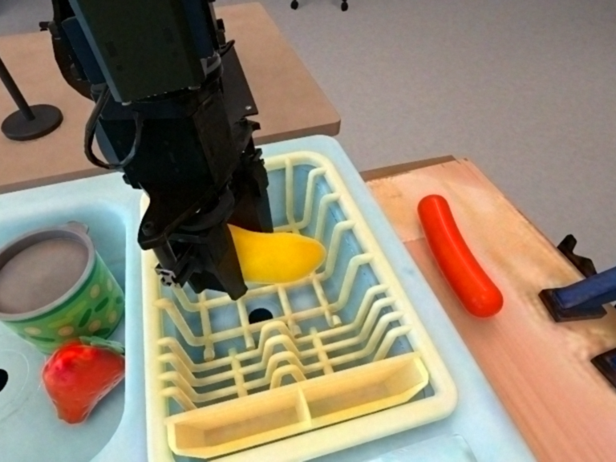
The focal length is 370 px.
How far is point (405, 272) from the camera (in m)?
0.20
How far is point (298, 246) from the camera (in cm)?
19.5
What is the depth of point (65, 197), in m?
0.25
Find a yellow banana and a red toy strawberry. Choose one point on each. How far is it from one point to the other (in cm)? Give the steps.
Yellow banana: pixel (263, 268), depth ≈ 18.8 cm
Red toy strawberry: pixel (95, 371), depth ≈ 19.2 cm
Difference in the image plane ≈ 10.3 cm
Depth difference = 19.2 − 18.8 = 0.4 cm
Total distance = √(difference in the image plane² + depth difference²) = √(10.3² + 0.4²) = 10.3 cm
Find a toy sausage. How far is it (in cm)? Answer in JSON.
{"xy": [481, 304], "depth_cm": 25.0}
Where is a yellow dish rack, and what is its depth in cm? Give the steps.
Position in the image: (204, 435)
Edges: (144, 351), (396, 275)
Span in the image = √((396 − 144)² + (351 − 275)²) = 263 px
Actual span ≈ 12.9 cm
Depth = focal length × actual span ÷ span in the image = 370 × 12.9 ÷ 263 = 18.1 cm
